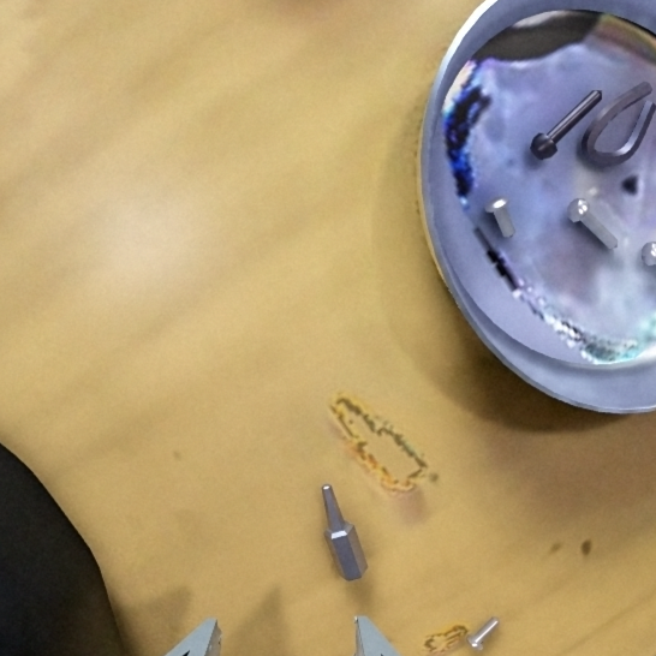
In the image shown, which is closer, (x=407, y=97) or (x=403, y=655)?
(x=407, y=97)

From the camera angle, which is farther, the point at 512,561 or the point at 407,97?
the point at 512,561

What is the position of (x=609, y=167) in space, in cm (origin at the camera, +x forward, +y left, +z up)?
(11.0, -5.9, 3.5)

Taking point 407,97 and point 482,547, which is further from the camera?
point 482,547

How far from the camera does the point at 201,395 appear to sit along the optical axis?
121mm

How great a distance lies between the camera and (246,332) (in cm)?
11.9

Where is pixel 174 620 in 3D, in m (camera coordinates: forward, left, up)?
(0.133, 0.040, -0.075)

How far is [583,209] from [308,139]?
5.6cm

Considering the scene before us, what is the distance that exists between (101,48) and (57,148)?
0.02m

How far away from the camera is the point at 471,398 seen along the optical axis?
122 mm

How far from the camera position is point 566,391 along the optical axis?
0.340ft

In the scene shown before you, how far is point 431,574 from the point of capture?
5.17 inches

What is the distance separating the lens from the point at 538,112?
10.8 cm

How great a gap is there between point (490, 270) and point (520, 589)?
0.270 feet

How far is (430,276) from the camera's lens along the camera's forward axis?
11.7 cm

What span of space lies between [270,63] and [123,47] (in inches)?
1.23

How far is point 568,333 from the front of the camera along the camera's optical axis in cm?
11.7

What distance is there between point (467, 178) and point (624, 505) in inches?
3.52

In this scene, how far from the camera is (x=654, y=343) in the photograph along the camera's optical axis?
4.64 inches

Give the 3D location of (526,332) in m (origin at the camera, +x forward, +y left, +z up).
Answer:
(0.117, -0.042, -0.001)

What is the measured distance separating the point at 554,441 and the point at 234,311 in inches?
3.04
